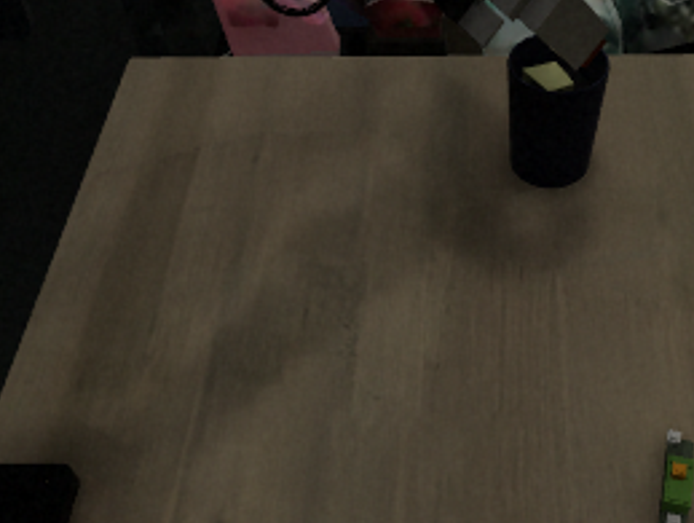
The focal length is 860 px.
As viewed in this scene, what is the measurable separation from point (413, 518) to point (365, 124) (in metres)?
0.366

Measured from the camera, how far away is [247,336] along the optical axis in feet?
1.983

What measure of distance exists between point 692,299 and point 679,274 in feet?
0.078

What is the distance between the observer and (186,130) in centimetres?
76.4

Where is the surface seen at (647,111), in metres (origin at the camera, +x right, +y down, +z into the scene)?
(0.254, -0.126, 0.726)

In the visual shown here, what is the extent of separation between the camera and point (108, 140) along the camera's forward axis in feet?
2.505

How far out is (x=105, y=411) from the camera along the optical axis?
57.4 centimetres

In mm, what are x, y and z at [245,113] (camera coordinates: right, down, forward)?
(-81, -119, 772)

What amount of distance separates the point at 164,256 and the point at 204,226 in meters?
0.039

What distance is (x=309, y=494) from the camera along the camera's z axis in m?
0.514

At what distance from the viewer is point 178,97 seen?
79.5 centimetres

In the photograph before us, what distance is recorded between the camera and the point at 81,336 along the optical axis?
62.1cm

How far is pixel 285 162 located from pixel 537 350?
0.886 ft

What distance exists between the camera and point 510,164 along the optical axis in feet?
2.286

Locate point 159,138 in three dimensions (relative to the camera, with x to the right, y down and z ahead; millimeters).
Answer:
(-148, -96, 760)

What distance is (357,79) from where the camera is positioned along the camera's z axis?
0.791m
